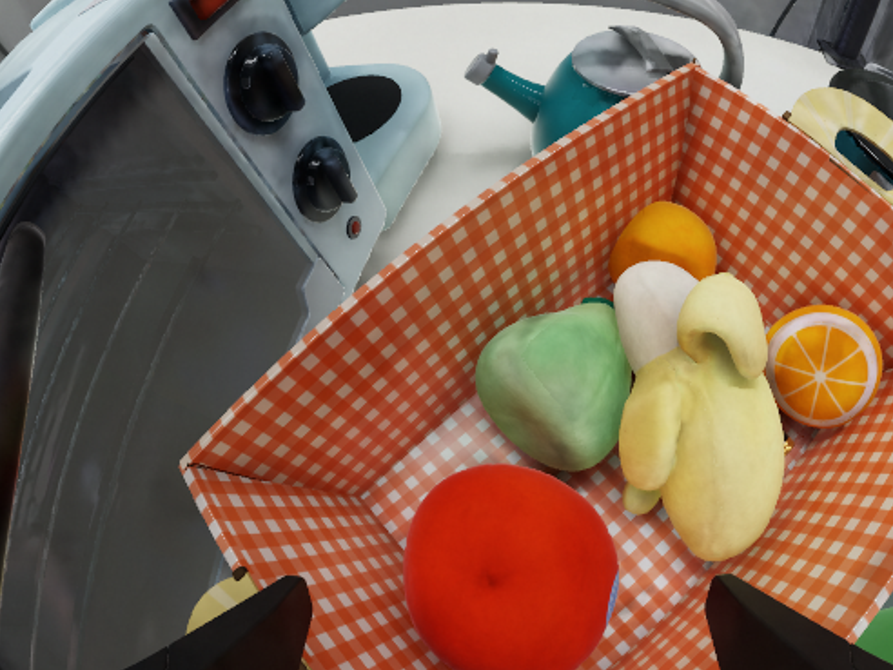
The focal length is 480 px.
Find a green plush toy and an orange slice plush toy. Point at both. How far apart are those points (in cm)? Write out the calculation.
Green plush toy: at (554, 356), depth ≈ 16.4 cm
Orange slice plush toy: at (830, 380), depth ≈ 16.9 cm
Difference across the image ≈ 11.9 cm
Depth difference = 16.9 - 16.4 = 0.5 cm
Total distance = √(difference across the image² + depth difference²) = √(11.9² + 0.5²) = 11.9 cm
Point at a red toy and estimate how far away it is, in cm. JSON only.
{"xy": [489, 581], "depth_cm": 12.6}
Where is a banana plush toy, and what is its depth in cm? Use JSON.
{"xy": [697, 335], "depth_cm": 15.1}
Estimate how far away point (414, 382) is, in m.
0.187
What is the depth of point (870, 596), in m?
0.100
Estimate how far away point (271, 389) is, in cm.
13.9
